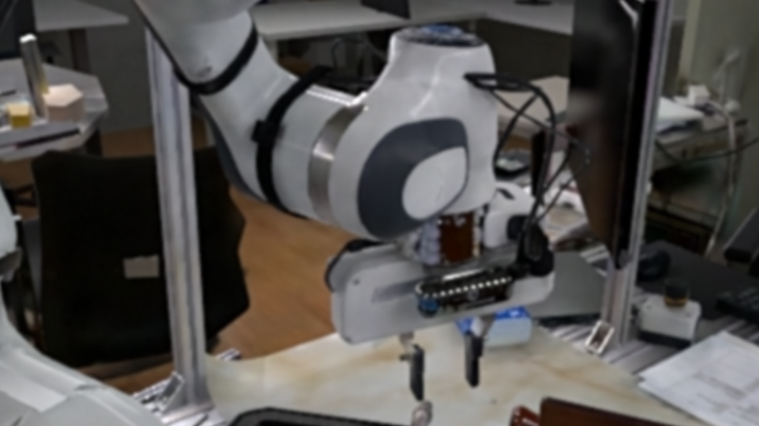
Prompt: What would you say the width of the stop switch near (657, 327) is? Measure in feet.
Response: Best guess: 0.3 ft.

Prompt: So how far away from us is the stop switch near (657, 327) in this picture? Measure in feet.
Response: Somewhere near 4.4 ft.

